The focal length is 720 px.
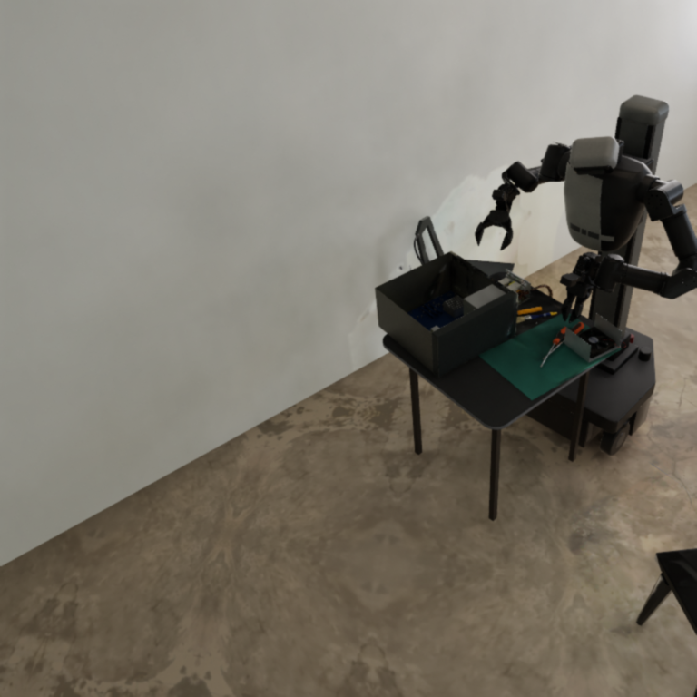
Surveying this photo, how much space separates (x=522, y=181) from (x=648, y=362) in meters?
1.083

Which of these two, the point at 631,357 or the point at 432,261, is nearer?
the point at 432,261

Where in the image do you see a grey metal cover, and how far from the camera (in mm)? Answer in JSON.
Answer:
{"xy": [580, 347], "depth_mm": 2783}

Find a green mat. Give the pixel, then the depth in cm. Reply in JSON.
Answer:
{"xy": [524, 361], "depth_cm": 282.0}

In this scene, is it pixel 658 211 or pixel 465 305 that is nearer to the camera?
pixel 658 211

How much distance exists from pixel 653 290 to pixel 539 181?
27.31 inches

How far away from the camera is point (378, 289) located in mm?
2964

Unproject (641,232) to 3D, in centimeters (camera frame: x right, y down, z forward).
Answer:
(119.5, -47.2, 294.5)

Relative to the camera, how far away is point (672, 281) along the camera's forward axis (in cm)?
254.1

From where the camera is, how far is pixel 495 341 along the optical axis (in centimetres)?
289.0

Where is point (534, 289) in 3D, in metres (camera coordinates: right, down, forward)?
(0.801, -0.257, 3.116)

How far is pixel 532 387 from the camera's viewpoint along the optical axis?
8.898 ft

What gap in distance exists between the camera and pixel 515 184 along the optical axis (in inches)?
117.25

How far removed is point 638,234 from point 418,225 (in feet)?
3.335

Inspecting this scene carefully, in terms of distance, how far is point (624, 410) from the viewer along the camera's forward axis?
10.293 feet

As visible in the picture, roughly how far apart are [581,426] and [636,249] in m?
0.822

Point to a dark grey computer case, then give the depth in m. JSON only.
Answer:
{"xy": [457, 313], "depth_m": 3.047}

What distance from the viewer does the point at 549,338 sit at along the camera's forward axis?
9.537 ft

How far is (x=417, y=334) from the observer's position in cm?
280.4

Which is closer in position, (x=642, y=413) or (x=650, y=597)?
(x=650, y=597)
